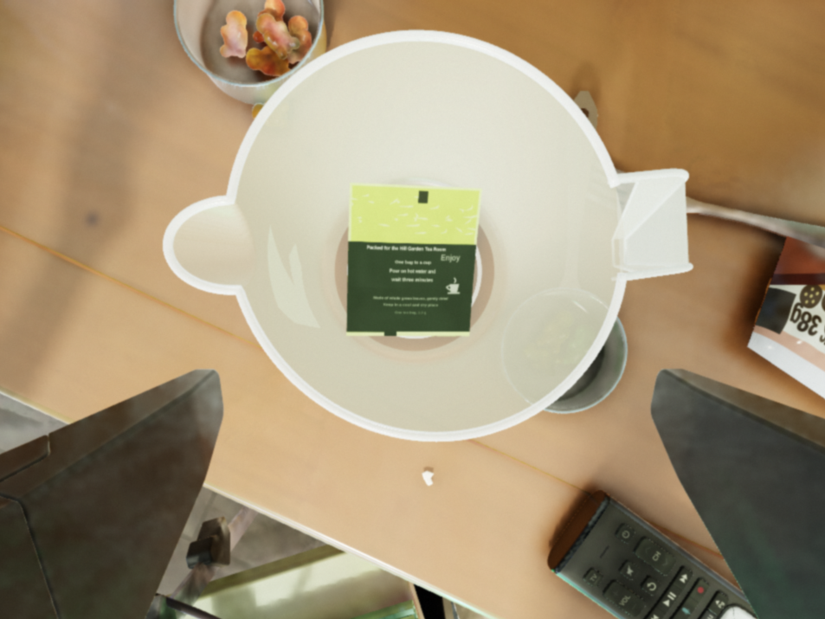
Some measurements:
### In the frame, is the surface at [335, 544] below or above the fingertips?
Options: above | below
below

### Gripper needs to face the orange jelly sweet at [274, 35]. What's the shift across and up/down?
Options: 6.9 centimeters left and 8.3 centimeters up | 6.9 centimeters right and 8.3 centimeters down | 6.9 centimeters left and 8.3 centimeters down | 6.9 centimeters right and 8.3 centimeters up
6.9 centimeters left and 8.3 centimeters up

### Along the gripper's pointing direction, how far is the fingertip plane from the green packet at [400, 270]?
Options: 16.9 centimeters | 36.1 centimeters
16.9 centimeters

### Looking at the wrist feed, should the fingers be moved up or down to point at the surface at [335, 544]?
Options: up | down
down

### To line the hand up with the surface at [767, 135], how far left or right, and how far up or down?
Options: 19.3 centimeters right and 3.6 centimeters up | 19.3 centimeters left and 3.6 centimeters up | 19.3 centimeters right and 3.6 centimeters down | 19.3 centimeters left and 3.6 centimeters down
19.3 centimeters right and 3.6 centimeters up

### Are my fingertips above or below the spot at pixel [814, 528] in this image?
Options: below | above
above

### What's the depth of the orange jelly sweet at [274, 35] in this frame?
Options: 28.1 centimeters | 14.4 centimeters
28.1 centimeters

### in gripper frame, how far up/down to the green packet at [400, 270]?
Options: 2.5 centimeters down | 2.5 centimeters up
2.5 centimeters down

